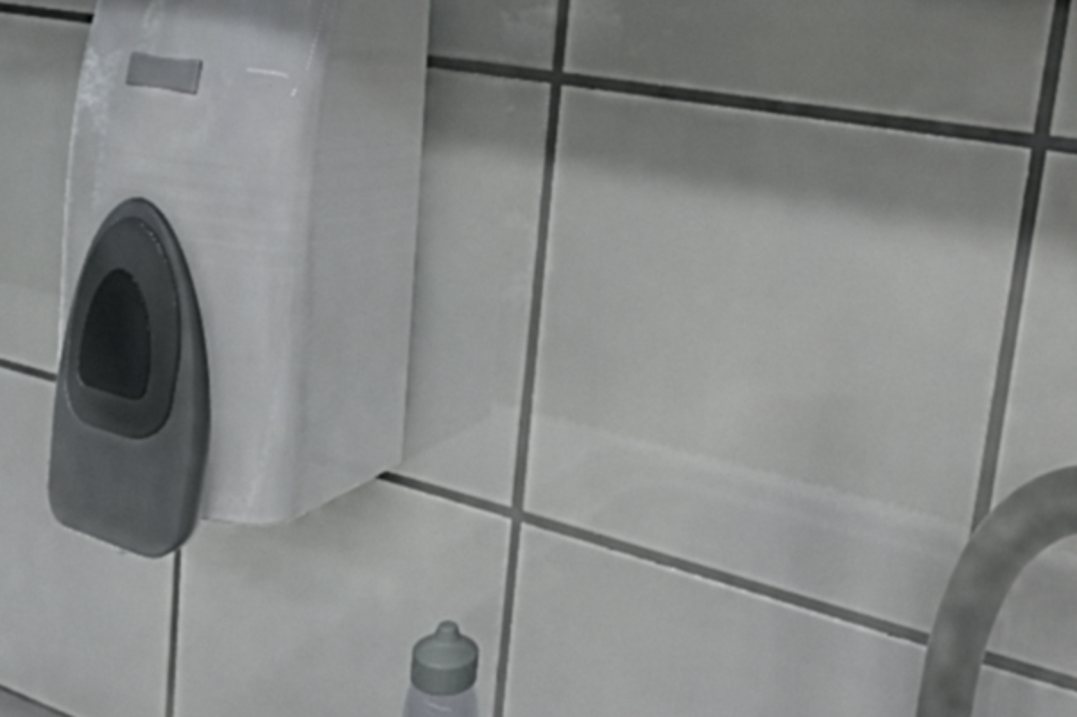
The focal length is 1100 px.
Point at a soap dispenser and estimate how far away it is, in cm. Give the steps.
Position in the image: (142, 375)
Edge pixels: (121, 553), (149, 201)
Size in pixels = sqrt((149 - 121)^2 + (553 - 201)^2) = 353 px
Real size: about 14.3 cm
Distance from the camera = focal length * real size / size in pixels = 1100 * 14.3 / 353 = 44.6 cm
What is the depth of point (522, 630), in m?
0.514
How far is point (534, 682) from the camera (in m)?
0.514
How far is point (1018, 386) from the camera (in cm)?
41.6
